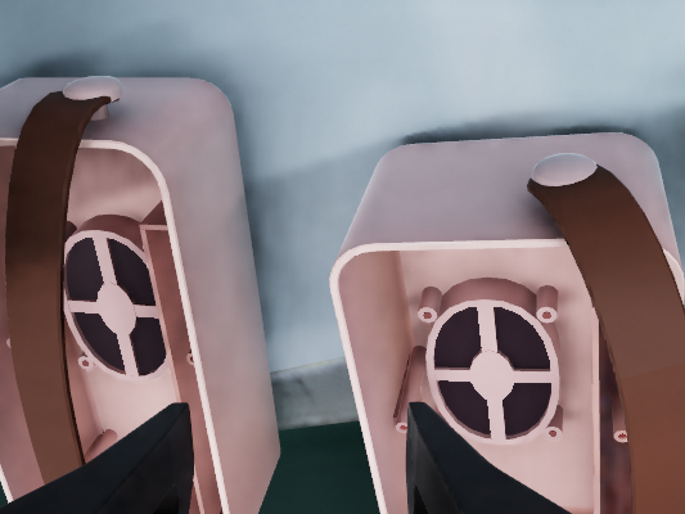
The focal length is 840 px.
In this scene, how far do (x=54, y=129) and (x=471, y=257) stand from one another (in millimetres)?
134

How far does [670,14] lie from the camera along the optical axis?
229 millimetres

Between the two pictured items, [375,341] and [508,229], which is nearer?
[508,229]

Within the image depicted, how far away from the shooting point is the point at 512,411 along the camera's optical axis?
0.297m

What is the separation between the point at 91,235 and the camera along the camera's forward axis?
0.962 ft

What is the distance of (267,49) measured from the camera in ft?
0.862

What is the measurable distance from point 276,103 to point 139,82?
4.4cm

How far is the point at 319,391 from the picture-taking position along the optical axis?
1.091 feet

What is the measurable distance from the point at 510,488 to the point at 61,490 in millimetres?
53

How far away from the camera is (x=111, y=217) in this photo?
11.76 inches

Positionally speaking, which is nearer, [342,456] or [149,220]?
[149,220]

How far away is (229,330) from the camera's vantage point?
0.274 meters

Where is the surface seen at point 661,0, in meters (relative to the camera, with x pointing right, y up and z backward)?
(0.086, 0.069, -0.228)

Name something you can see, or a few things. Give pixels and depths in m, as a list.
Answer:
- brown strap (53, 450): 0.238 m

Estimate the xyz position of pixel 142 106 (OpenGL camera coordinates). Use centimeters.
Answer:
(-5.8, 4.4, -24.3)

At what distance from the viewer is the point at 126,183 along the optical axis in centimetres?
29.3

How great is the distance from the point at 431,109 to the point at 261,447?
0.462 ft

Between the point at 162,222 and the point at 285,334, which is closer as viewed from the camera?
the point at 162,222
